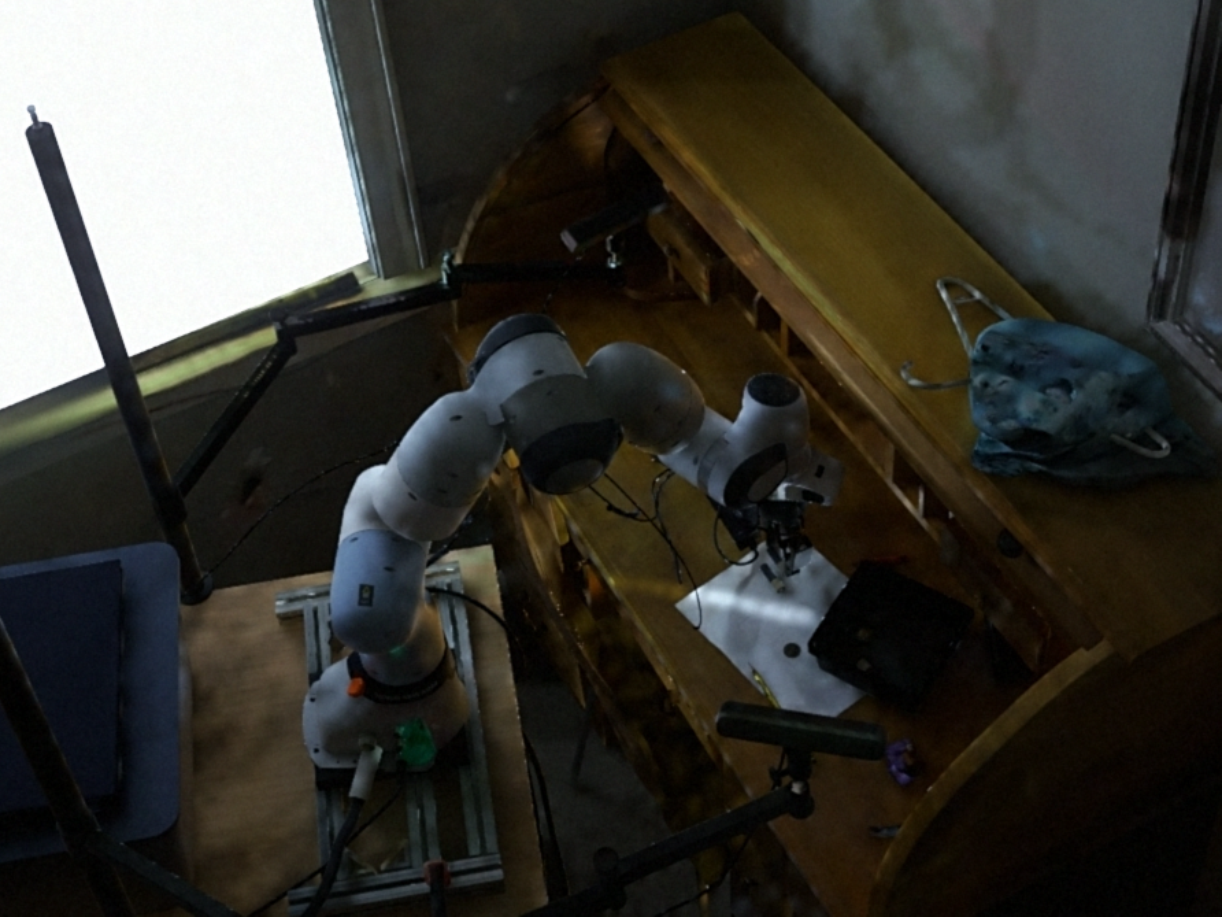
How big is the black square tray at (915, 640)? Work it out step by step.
Physical size ≈ 17.6 cm
Edges: (830, 605), (947, 664)
Size in pixels = √((947 - 830)² + (664 - 605)²) = 131 px
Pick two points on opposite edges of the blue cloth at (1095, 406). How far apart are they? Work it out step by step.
Physical size ≈ 25.9 cm
Edges: (968, 391), (1179, 416)
Size in pixels = √((1179 - 968)² + (416 - 391)²) = 212 px
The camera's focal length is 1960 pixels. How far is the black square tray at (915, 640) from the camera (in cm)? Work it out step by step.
Distance from the camera = focal length · physical size / size in pixels = 1960 · 17.6 / 131 = 263.3 cm
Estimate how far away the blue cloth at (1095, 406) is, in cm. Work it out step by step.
Distance from the camera = focal length · physical size / size in pixels = 1960 · 25.9 / 212 = 239.5 cm
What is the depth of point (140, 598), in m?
2.61
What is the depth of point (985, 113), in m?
2.58
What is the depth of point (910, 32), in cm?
268.8
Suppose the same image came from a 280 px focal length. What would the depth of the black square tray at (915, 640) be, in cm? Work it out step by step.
Distance from the camera = focal length · physical size / size in pixels = 280 · 17.6 / 131 = 37.6 cm
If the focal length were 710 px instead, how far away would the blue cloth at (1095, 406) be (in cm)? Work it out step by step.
Distance from the camera = focal length · physical size / size in pixels = 710 · 25.9 / 212 = 86.7 cm
